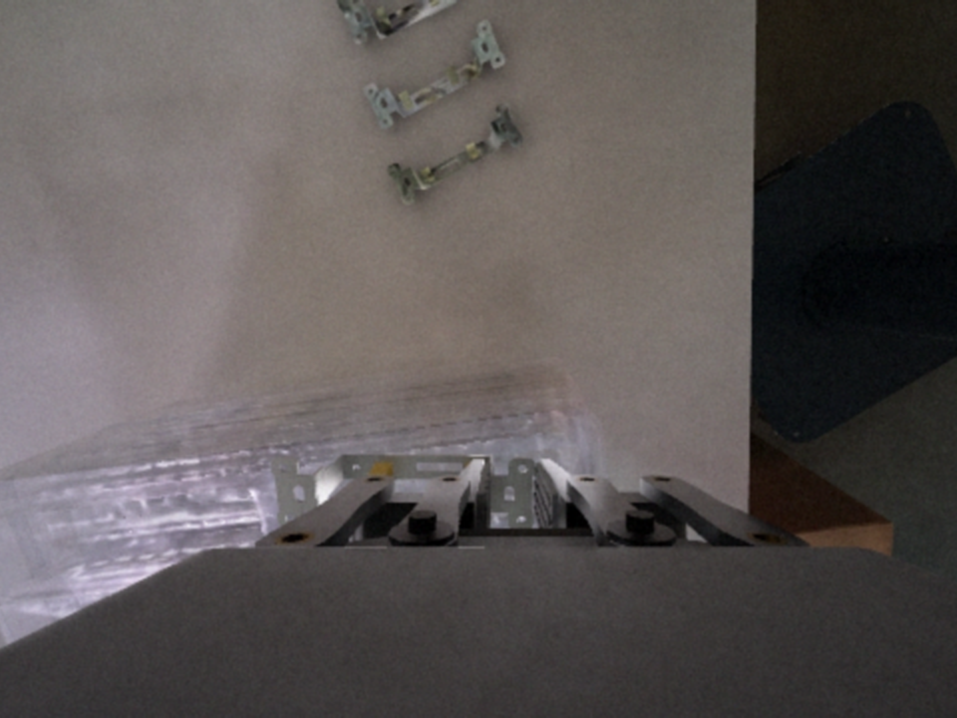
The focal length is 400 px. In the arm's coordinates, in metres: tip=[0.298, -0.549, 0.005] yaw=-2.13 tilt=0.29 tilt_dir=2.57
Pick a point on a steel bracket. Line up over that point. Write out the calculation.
Steel bracket: at (381, 26)
Spot straight below the gripper: (510, 453)
Offset right in the picture ≈ -0.093 m
Offset up in the picture ≈ 0.267 m
Picture right, in the arm's axes = (cos(yaw), sin(yaw)) = (cos(-2.13), sin(-2.13)) = (-0.531, -0.848)
Picture up, in the arm's axes = (-sin(yaw), cos(yaw)) = (0.848, -0.531)
Move = offset right × picture right + offset up × picture up = -0.093 × (-0.531, -0.848) + 0.267 × (0.848, -0.531) = (0.276, -0.063) m
Target = tip + move = (0.298, -0.549) + (0.276, -0.063) = (0.574, -0.612) m
Length of the move = √(0.276² + (-0.063)²) = 0.283 m
Lined up already (within 0.02 m)? 0.283 ≥ 0.02, so no
